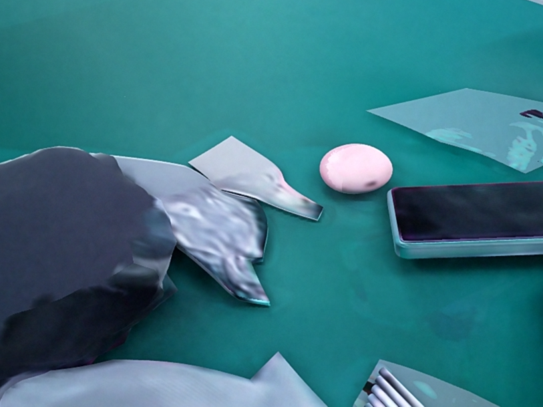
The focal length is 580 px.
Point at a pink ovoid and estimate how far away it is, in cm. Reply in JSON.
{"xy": [357, 174], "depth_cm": 40.2}
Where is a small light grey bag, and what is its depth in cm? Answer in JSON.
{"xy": [252, 176], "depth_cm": 43.0}
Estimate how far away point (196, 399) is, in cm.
27.7
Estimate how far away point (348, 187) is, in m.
0.40
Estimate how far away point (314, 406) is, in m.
0.28
